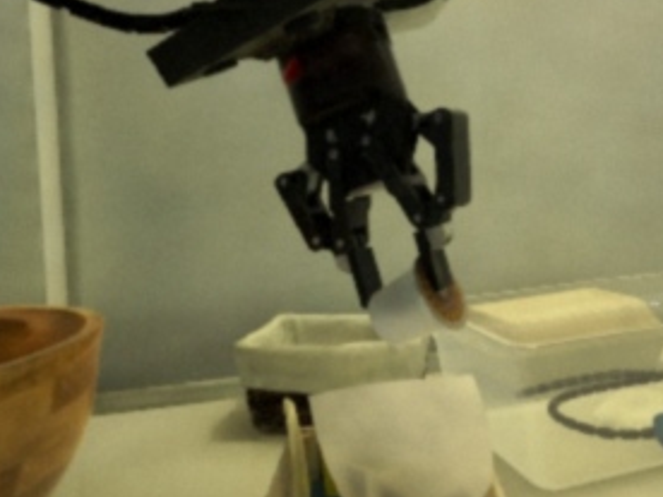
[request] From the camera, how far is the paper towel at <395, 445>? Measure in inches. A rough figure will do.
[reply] Close to 16 in.
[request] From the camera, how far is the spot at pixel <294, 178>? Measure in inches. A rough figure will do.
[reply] Close to 16 in.
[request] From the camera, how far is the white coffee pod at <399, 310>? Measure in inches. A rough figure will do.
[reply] Close to 14 in.
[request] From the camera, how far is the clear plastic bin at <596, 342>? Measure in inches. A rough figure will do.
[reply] Close to 17 in.
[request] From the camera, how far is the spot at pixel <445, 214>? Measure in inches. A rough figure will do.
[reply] Close to 14 in.
